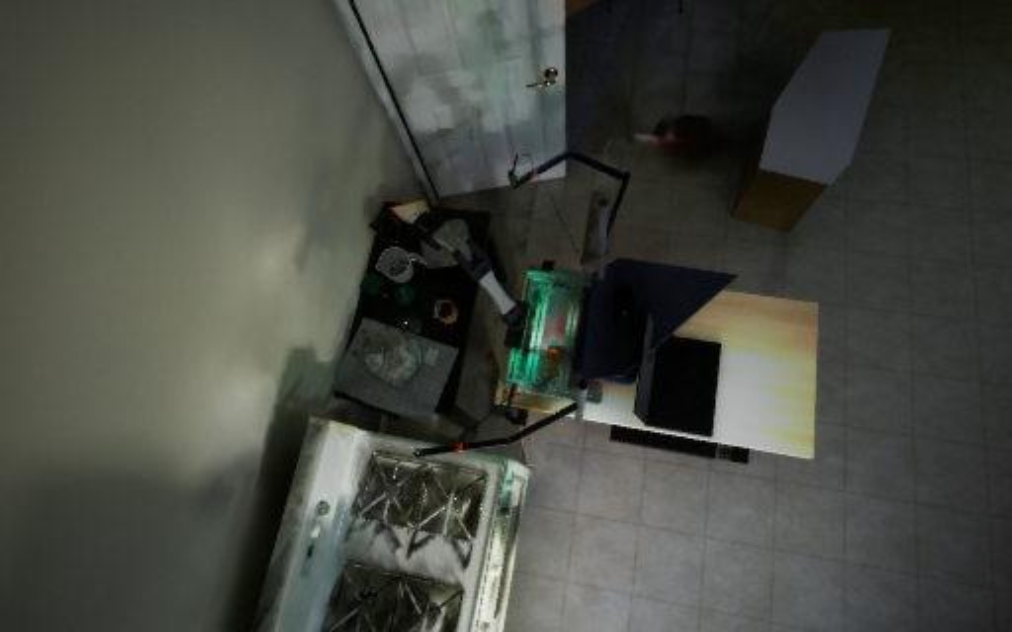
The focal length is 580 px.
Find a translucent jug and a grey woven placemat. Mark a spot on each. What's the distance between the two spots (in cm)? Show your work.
Translucent jug: at (396, 259), depth ≈ 249.8 cm
Grey woven placemat: at (437, 362), depth ≈ 237.1 cm
Offset in the image plane ≈ 47.5 cm
Depth offset = 249.8 − 237.1 = 12.7 cm
Straight-line distance = √(offset in the image plane² + depth offset²) = √(47.5² + 12.7²) = 49.2 cm
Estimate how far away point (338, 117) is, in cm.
213.2
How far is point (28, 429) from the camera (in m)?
1.092
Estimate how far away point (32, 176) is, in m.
1.037
